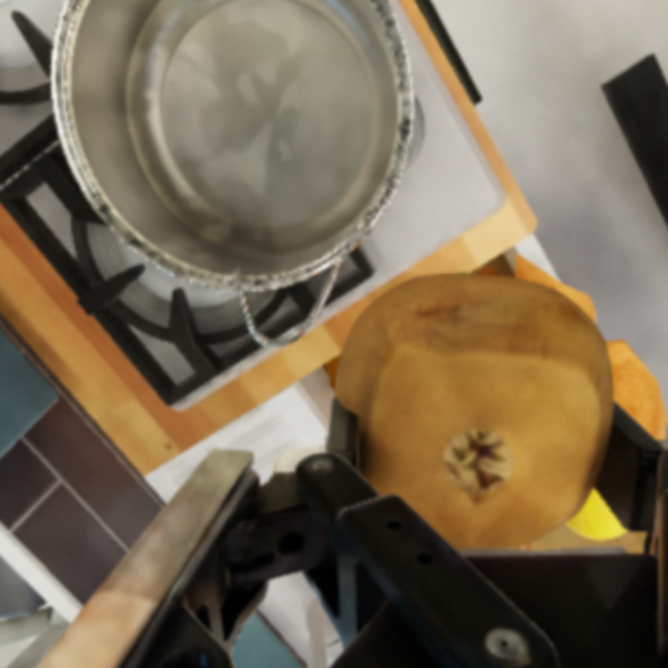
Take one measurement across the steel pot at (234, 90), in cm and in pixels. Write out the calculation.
Actual span ≈ 12.5 cm
Edges: (63, 150), (407, 150)
Span in the image = 407 − 63 = 344 px
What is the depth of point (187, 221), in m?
0.260
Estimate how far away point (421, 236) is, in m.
0.287
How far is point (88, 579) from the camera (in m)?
0.276
